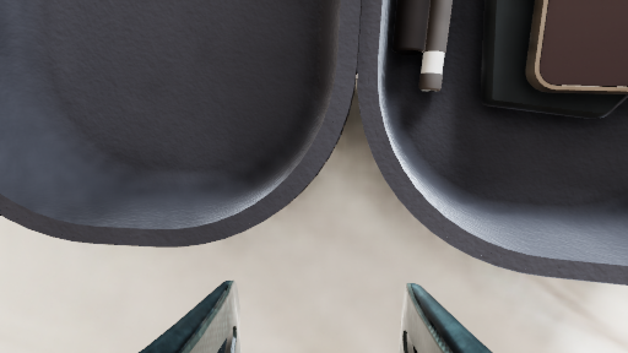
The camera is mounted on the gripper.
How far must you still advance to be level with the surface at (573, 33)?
about 71 millimetres
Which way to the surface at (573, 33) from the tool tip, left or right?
right
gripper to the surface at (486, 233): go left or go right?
right
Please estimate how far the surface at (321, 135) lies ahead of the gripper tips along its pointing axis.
about 47 millimetres
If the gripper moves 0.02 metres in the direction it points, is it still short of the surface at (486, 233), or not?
yes
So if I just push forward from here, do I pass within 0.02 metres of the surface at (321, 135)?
no
